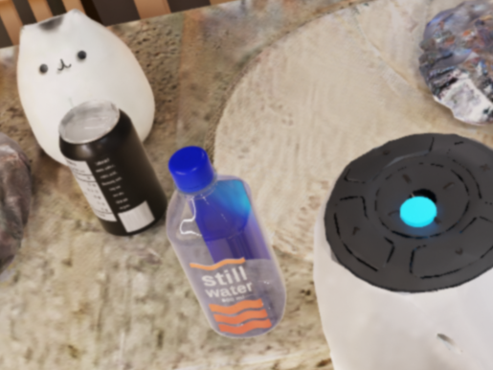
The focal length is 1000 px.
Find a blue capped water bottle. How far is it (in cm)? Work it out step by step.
Pixel: (220, 244)
Opposite edges: (183, 270), (268, 238)
Apparent size = √((268 - 183)² + (270 - 238)²) = 91 px
Actual size ≈ 7.0 cm
Depth = focal length · actual size / apparent size = 1000 · 7.0 / 91 = 76.9 cm
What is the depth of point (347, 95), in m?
1.012
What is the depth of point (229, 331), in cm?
80.2
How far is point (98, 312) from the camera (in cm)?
86.8
